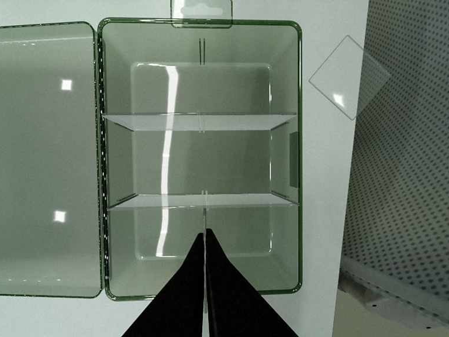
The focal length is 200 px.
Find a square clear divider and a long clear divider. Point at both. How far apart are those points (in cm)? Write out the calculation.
Square clear divider: at (344, 75), depth ≈ 16.3 cm
Long clear divider: at (268, 199), depth ≈ 13.3 cm
Difference across the image ≈ 12.2 cm
Depth difference = 16.3 − 13.3 = 3.0 cm
Straight-line distance = √(difference across the image² + depth difference²) = √(12.2² + 3.0²) = 12.6 cm
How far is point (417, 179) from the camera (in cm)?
18.8
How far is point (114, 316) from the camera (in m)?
0.16
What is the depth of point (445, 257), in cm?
13.9
